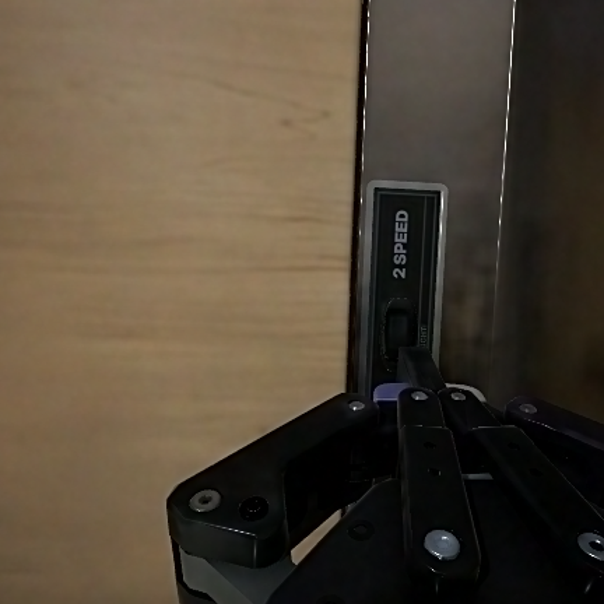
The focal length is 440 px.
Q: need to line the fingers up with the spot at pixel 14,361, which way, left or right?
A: left
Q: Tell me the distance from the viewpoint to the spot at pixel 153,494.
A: about 7.9 in
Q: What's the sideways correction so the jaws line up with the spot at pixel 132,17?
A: left: 4.5 in
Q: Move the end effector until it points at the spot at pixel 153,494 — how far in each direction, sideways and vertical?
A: left: 4.4 in; down: 2.6 in
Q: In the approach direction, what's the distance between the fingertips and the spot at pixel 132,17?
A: about 2.8 in
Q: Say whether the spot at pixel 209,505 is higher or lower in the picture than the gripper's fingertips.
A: lower
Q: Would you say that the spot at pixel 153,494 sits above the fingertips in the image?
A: no
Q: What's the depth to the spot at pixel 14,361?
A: about 7.7 in
